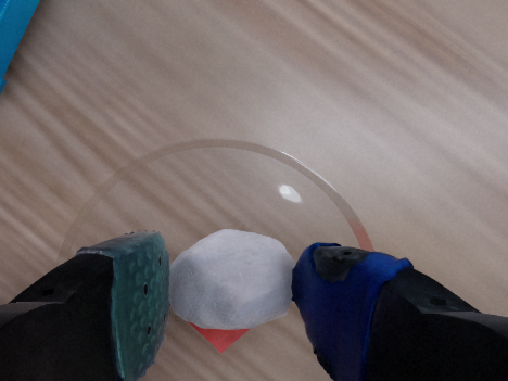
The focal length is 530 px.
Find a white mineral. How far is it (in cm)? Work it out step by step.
Location: (248, 291)
Endpoints: (169, 279), (291, 279)
Apparent span = 291 - 169 = 122 px
Actual span: about 2.7 cm
Depth = focal length * actual span / apparent span = 530 * 2.7 / 122 = 11.7 cm
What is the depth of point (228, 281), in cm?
11.0
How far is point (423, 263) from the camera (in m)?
0.17
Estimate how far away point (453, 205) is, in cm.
16.8
